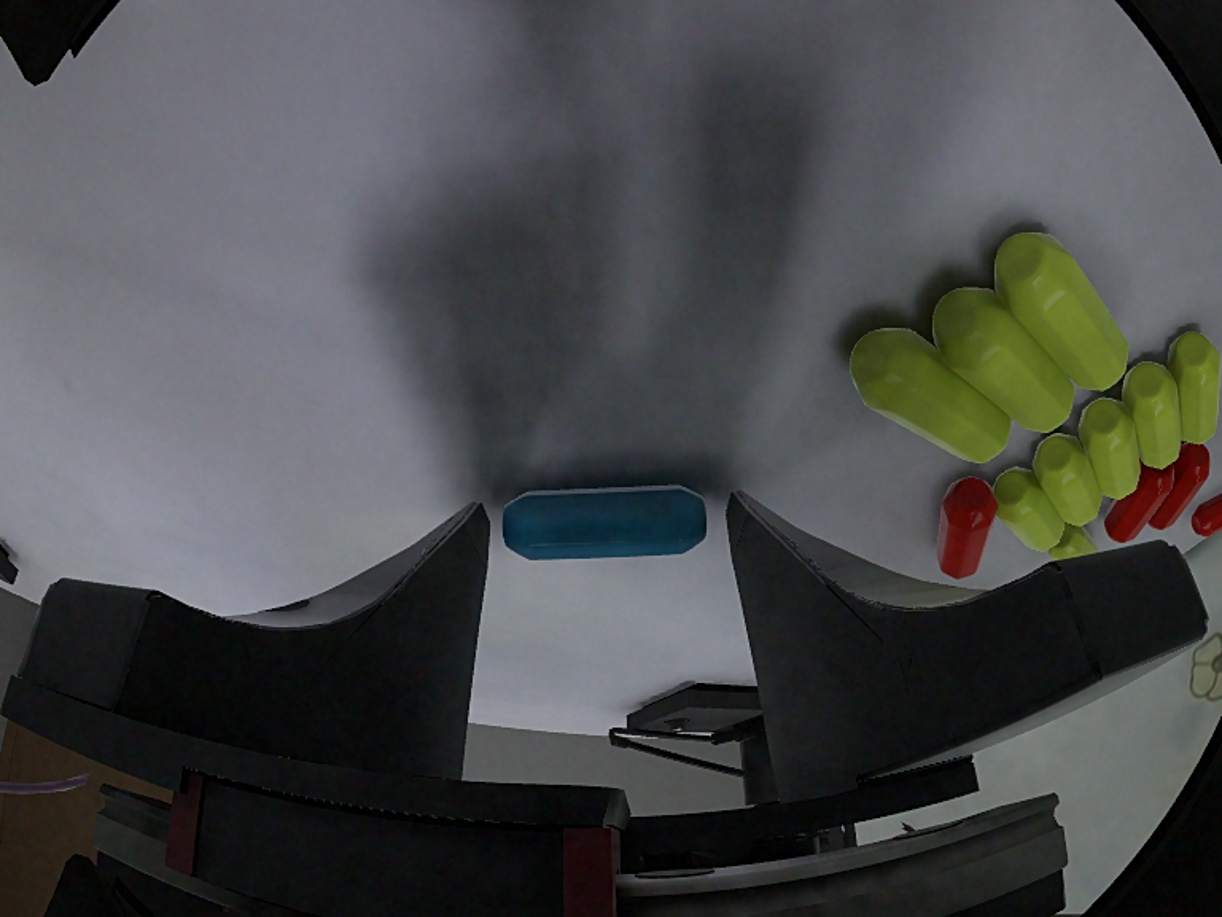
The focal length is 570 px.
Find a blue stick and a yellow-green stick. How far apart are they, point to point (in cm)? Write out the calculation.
Blue stick: at (560, 529), depth ≈ 13.8 cm
Yellow-green stick: at (1073, 320), depth ≈ 8.0 cm
Offset across the image ≈ 10.9 cm
Depth offset = 13.8 - 8.0 = 5.8 cm
Distance = √(offset across the image² + depth offset²) = √(10.9² + 5.8²) = 12.3 cm
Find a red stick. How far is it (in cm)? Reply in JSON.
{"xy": [961, 511], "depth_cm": 14.2}
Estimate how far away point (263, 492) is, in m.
0.148
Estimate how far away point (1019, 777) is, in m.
0.311
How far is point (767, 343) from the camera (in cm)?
11.0
